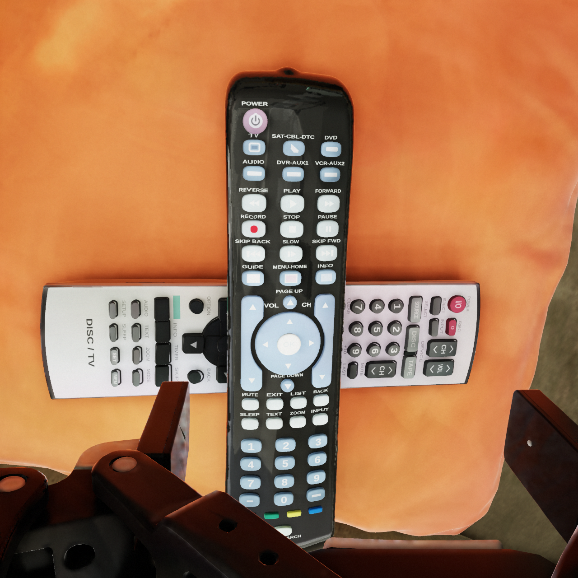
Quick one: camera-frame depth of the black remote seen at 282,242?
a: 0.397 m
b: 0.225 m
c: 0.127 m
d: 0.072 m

b

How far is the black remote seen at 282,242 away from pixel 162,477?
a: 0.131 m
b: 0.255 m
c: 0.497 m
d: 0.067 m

a

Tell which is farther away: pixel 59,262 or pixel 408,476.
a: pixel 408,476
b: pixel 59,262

a

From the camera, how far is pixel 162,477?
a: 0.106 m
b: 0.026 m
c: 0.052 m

a

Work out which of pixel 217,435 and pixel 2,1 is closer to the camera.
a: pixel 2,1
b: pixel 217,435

a

